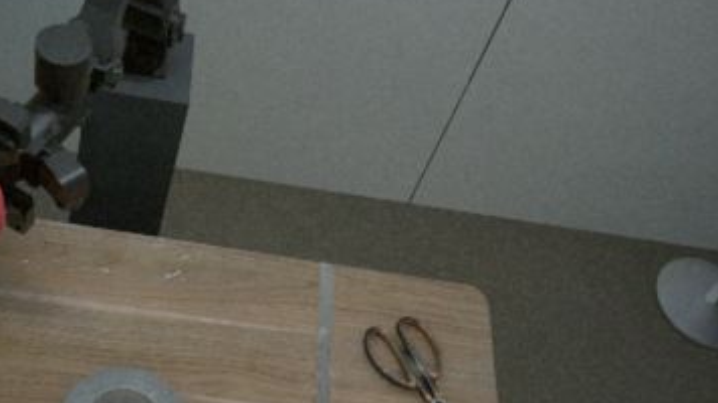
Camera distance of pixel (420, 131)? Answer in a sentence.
Pixel (420, 131) lies at roughly 258 cm from the camera.
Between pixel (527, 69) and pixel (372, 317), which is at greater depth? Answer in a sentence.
Between pixel (527, 69) and pixel (372, 317), the more distant from the lens is pixel (527, 69).
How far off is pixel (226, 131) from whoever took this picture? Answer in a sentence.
The z-distance from the camera to pixel (226, 131) is 256 cm.
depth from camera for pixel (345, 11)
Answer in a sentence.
Seen from the camera, pixel (345, 11) lies at a depth of 230 cm.
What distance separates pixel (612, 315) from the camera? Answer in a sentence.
Relative to the camera, pixel (612, 315) sits at a depth of 273 cm.
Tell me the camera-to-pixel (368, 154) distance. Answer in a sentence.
The distance between the lens and pixel (368, 154) is 263 cm.
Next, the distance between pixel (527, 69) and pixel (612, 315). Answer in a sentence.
As the crow flies, pixel (527, 69) to pixel (612, 315) is 66 cm.
